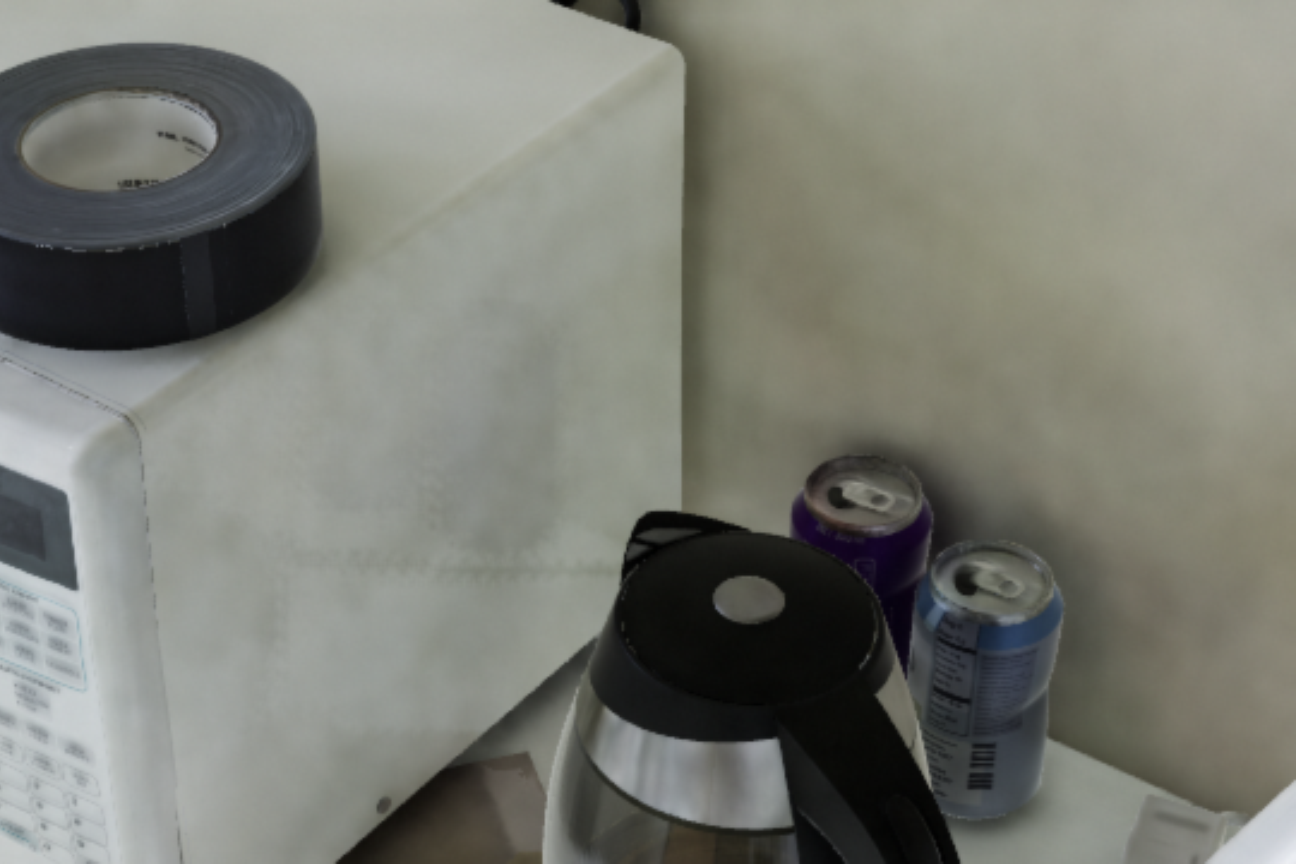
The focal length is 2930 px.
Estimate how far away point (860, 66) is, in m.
1.278
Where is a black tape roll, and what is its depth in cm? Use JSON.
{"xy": [73, 164], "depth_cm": 119.0}
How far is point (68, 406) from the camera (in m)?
1.088
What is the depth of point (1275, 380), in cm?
122.4
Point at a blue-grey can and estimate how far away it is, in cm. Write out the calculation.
Position in the image: (982, 632)
Opposite edges: (969, 818), (994, 540)
Span in the image = √((994 − 969)² + (818 − 540)²) = 279 px
Actual span ≈ 12.9 cm
Depth = focal length × actual span / span in the image = 2930 × 12.9 / 279 = 135.5 cm
